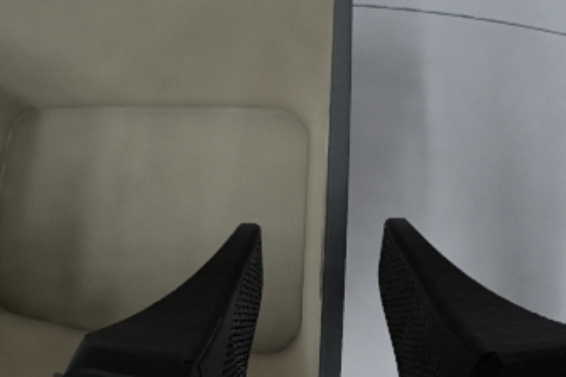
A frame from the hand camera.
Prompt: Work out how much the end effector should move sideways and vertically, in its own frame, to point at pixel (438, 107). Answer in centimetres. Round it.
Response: Right by 11 cm and down by 3 cm.

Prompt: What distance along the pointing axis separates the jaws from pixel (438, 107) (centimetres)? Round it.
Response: 25 cm.

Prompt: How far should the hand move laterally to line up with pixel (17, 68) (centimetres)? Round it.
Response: Left by 25 cm.

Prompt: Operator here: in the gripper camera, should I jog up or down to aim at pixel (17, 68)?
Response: Up.

